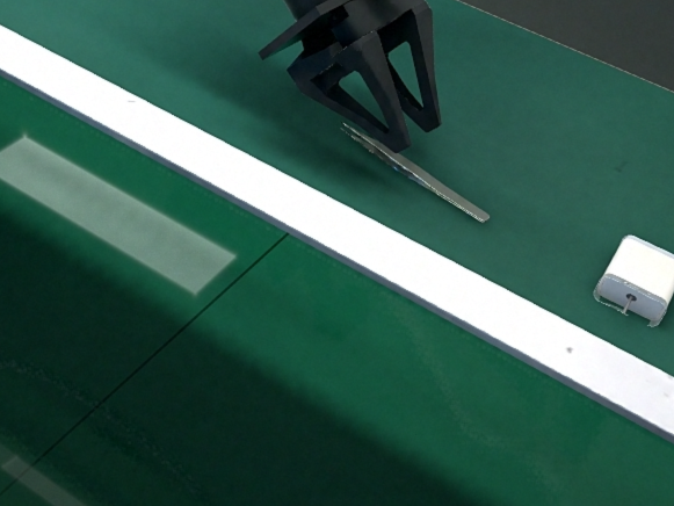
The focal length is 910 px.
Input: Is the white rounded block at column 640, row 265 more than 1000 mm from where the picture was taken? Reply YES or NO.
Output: NO.
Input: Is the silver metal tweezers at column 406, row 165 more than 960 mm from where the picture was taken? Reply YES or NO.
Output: NO.
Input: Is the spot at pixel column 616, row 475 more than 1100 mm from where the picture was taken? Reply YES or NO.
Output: NO.
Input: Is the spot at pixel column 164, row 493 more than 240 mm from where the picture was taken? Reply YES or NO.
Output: YES.
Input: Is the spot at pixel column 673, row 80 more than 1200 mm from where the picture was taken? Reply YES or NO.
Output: YES.
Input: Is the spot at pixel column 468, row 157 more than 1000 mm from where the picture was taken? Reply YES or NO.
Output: NO.
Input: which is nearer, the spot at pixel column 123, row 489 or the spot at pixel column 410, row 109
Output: The spot at pixel column 123, row 489.
